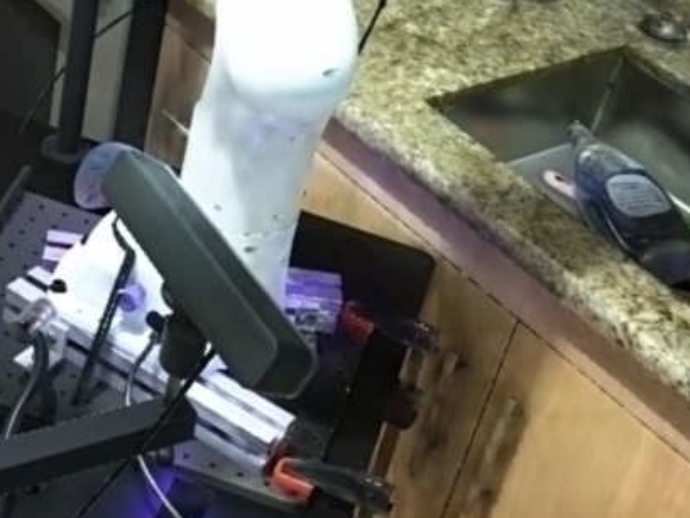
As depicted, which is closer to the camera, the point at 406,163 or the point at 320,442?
the point at 320,442

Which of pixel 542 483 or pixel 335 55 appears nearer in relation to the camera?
pixel 335 55

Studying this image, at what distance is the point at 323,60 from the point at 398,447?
0.80m

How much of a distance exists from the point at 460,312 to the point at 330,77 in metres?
0.60

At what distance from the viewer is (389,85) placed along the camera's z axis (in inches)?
66.52

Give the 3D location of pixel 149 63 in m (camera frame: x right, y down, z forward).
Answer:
(-0.260, -0.260, 1.941)

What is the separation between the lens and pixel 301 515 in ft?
4.19

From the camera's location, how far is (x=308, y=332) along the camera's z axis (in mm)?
1454

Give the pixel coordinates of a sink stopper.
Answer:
(658, 27)

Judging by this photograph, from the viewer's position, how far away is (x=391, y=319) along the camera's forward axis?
147.5 centimetres

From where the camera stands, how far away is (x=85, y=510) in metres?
0.83

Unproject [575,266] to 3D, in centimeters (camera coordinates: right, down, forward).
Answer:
(23.6, 0.8, 147.6)

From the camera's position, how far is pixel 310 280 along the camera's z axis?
57.48 inches

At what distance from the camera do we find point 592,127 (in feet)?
6.56

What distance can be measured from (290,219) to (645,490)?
1.656ft

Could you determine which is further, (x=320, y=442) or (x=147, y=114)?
(x=147, y=114)

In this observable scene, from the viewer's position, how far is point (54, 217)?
4.977ft

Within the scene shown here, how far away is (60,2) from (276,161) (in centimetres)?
86.9
